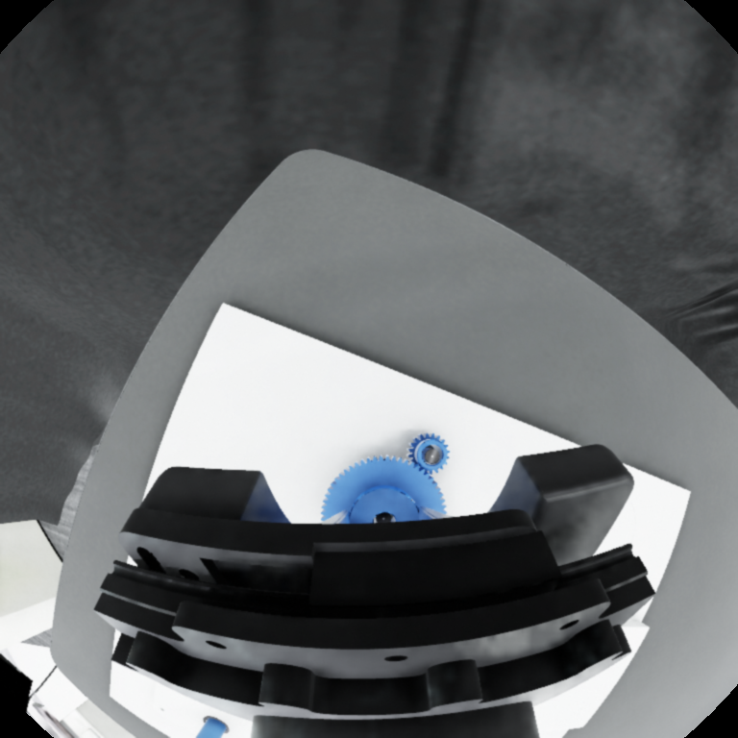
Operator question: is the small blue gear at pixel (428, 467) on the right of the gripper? yes
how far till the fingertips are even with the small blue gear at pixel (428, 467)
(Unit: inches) 0.7 inches
